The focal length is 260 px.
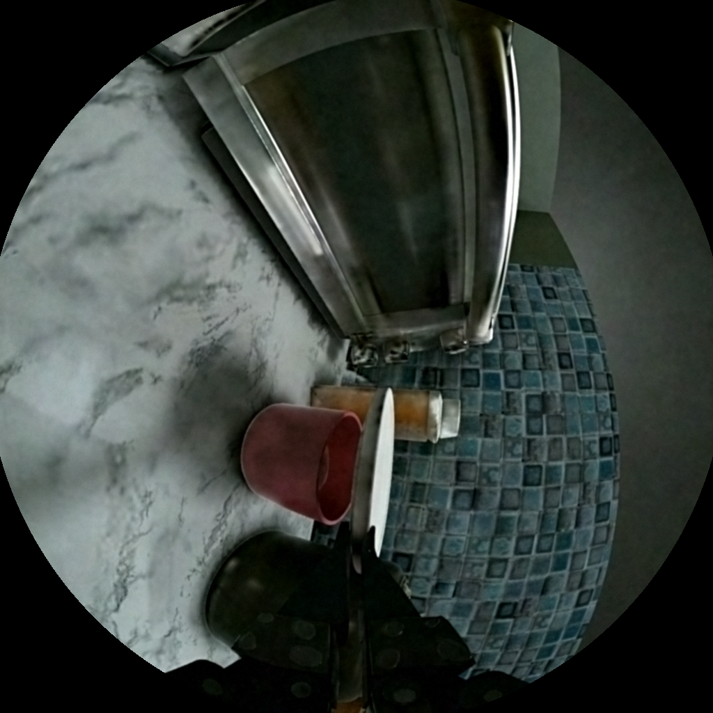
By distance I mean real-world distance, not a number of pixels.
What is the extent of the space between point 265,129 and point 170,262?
0.343ft

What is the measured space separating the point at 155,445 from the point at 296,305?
20.5 cm

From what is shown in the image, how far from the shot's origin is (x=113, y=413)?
0.310 feet

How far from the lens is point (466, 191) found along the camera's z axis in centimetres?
14.1

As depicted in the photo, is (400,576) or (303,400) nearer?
(400,576)

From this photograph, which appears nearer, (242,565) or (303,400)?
(242,565)

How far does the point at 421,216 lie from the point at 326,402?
225 mm

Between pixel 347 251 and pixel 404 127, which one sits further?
pixel 347 251

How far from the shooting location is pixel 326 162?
0.13 meters

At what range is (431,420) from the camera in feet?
0.84

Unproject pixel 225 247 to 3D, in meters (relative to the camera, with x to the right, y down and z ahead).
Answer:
(-0.105, -0.087, 0.173)

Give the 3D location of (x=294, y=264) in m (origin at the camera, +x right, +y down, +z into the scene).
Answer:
(-0.059, -0.088, 0.230)

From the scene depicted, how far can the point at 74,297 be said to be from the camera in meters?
0.07

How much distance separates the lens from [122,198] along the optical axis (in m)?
0.08

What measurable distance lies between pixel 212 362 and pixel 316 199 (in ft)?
0.47

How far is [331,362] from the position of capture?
368mm

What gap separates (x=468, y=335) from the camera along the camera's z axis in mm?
235
